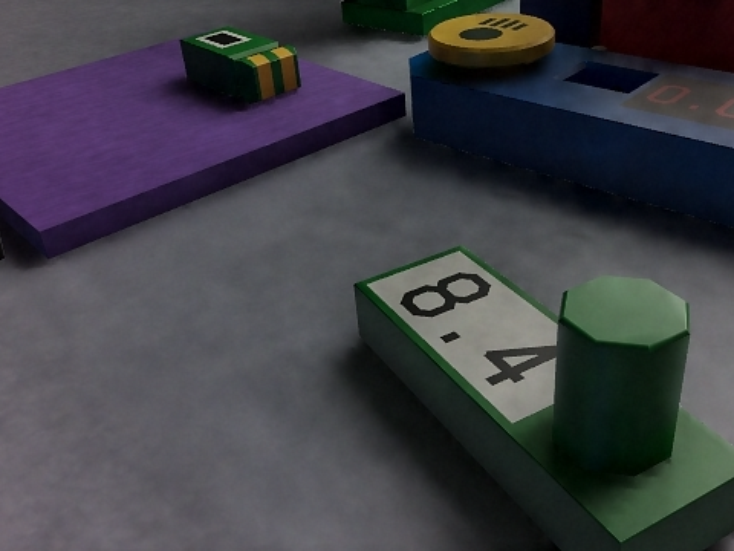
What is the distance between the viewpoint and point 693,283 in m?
0.18

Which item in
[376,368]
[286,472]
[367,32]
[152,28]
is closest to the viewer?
[286,472]

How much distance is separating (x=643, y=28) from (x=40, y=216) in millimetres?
198

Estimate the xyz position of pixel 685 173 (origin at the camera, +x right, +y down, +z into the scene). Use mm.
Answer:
(77, -25, 197)

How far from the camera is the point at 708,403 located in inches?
5.74

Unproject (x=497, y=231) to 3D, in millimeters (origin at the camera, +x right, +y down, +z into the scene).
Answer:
(32, -11, 204)

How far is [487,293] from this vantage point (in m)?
0.16

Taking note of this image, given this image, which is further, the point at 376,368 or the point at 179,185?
the point at 179,185

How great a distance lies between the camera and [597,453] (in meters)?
0.12

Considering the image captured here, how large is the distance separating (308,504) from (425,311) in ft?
0.14

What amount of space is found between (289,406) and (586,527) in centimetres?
6.3

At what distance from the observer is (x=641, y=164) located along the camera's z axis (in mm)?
204

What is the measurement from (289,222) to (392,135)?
6.0 centimetres

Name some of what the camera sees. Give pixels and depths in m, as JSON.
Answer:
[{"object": "green block", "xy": [516, 375], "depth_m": 0.136}, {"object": "purple square slab", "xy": [167, 156], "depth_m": 0.238}]

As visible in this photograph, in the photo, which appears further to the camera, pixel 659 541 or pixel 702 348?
pixel 702 348

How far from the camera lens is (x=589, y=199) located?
0.21m

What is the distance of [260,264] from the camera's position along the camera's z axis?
0.20 metres

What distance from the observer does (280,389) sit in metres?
0.16
